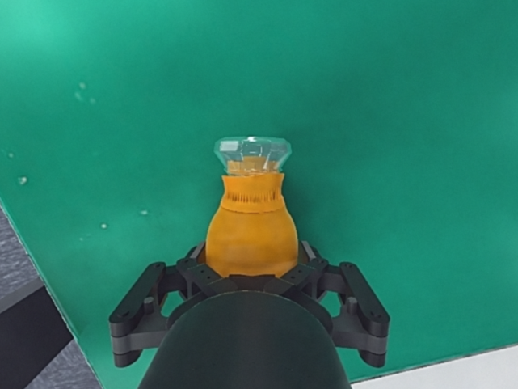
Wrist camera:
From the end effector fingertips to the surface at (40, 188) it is 9.0 inches.
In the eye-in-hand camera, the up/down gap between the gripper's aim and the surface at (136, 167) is 3.1 inches up.
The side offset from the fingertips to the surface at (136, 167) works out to 4.7 inches left.
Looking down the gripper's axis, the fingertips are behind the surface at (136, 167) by 0.7 inches.
